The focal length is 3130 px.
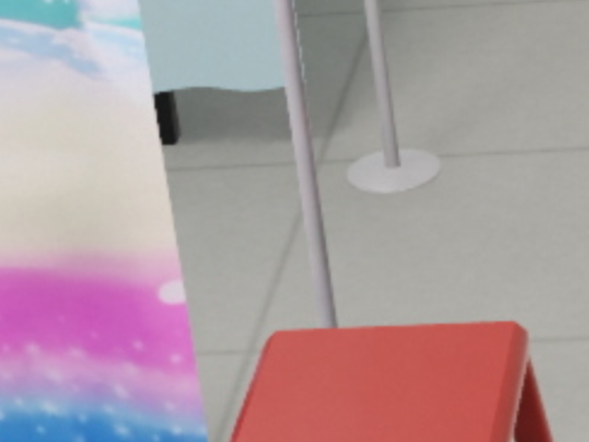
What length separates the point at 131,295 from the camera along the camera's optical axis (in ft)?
11.89

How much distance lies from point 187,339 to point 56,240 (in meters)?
0.19

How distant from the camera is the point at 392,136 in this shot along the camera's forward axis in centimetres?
458.9

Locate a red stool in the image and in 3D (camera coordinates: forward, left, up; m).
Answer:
(336, 394), at (3.052, -0.041, -0.169)

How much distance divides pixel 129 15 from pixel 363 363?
0.57 metres

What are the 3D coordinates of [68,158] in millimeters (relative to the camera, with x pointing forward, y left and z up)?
(3561, 257, 71)

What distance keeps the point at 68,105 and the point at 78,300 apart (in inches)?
9.83

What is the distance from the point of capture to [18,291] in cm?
365.4

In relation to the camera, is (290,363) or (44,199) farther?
(44,199)

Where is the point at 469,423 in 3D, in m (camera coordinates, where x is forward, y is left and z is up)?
(2.966, -0.166, -0.192)

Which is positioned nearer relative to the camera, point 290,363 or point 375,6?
point 290,363

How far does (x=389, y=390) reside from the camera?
3.05 metres

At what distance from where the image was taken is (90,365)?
367.9cm

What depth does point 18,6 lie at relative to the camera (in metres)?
3.49

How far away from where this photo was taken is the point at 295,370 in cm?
310.9

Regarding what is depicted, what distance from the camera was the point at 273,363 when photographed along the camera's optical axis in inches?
123.19

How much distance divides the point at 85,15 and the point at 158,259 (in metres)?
0.31

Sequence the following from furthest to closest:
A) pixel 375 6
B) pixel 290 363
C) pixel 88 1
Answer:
pixel 375 6
pixel 88 1
pixel 290 363
